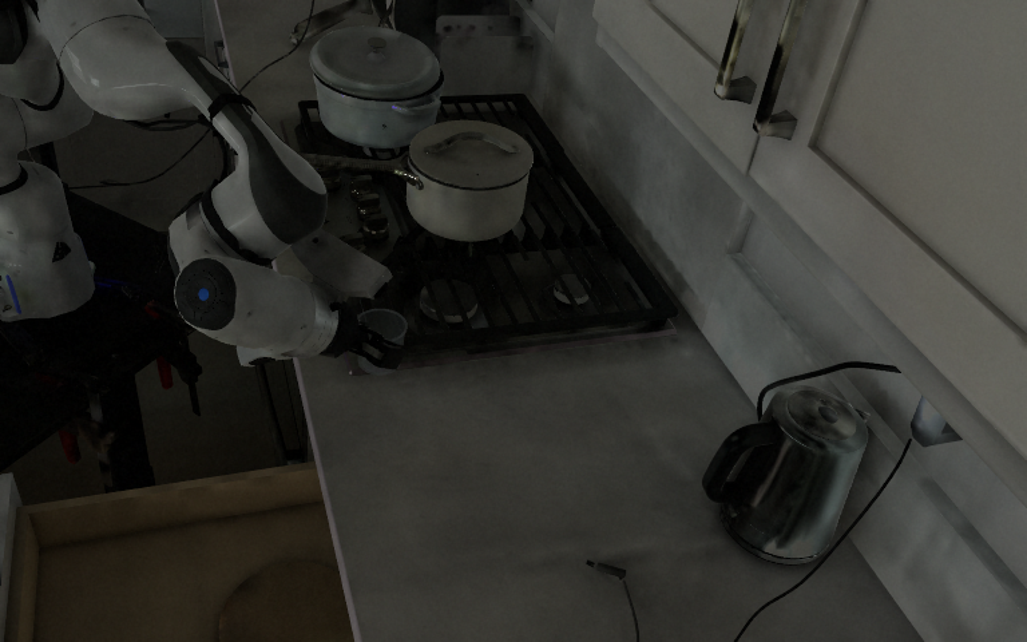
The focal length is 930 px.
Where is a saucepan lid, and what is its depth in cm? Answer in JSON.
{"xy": [499, 149], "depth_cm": 151.3}
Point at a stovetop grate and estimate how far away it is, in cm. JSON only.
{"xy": [559, 165], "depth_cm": 175.0}
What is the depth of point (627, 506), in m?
1.18
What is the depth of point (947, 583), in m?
1.03
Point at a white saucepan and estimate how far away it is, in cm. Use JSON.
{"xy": [444, 218], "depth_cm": 146.5}
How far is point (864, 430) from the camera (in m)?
1.07
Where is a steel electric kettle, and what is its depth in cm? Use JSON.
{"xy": [784, 495], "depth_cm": 107.7}
